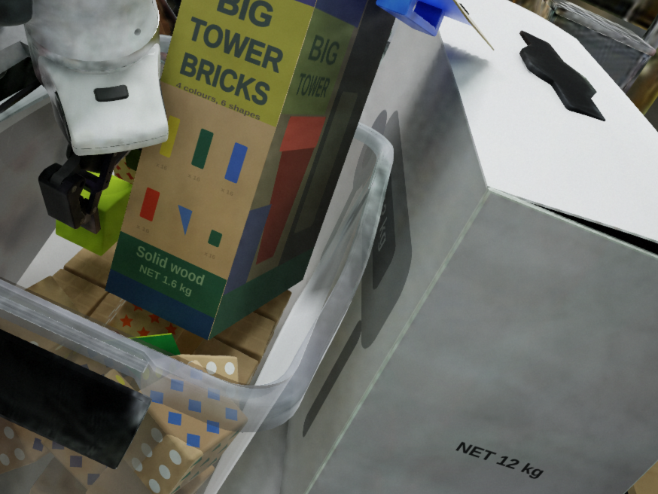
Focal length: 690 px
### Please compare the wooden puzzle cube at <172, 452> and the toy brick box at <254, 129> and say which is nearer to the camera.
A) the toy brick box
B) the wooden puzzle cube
B

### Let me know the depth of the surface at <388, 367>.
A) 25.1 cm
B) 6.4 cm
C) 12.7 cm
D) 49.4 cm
D

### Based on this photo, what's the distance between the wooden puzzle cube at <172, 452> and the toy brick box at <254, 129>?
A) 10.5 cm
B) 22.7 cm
B

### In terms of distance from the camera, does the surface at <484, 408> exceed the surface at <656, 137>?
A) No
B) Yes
A

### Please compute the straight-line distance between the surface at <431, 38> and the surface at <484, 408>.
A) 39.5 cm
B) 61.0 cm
A

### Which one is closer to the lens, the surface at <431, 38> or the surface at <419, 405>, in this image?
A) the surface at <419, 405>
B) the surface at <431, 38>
A

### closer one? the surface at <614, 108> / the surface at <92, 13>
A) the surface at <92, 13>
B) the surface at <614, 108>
A

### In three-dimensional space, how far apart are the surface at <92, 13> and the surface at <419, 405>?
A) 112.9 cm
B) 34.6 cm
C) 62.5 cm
B

